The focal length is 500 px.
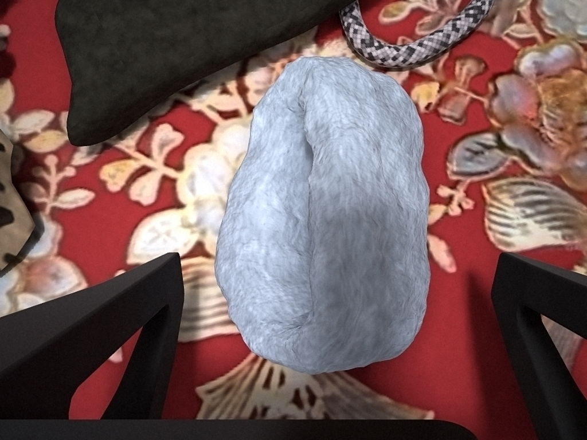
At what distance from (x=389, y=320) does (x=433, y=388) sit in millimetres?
47

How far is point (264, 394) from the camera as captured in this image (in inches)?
5.89

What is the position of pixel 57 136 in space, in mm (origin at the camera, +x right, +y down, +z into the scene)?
(-79, -28, 167)

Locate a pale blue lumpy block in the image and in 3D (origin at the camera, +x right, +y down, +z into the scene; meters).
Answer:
[318, 206], at (0.006, -0.003, 0.115)

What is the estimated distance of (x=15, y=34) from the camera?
175 millimetres

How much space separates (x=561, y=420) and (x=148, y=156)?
0.445 feet

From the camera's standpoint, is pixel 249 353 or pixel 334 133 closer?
pixel 334 133

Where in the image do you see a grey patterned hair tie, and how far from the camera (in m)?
(465,20), 0.168 m

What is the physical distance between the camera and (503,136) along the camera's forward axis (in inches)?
6.59

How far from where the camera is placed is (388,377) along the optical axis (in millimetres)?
151

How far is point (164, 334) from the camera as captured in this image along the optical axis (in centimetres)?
11.5

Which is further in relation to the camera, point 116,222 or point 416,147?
point 116,222

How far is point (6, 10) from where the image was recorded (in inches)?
6.95

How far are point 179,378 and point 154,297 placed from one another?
55mm

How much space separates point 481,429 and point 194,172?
0.12m

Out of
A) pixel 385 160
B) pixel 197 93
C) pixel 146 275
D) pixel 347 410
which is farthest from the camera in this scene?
pixel 197 93

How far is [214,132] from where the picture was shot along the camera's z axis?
16.7 cm

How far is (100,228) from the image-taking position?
0.16m

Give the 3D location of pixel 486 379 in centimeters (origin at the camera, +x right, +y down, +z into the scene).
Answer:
(5.8, 4.8, 15.1)
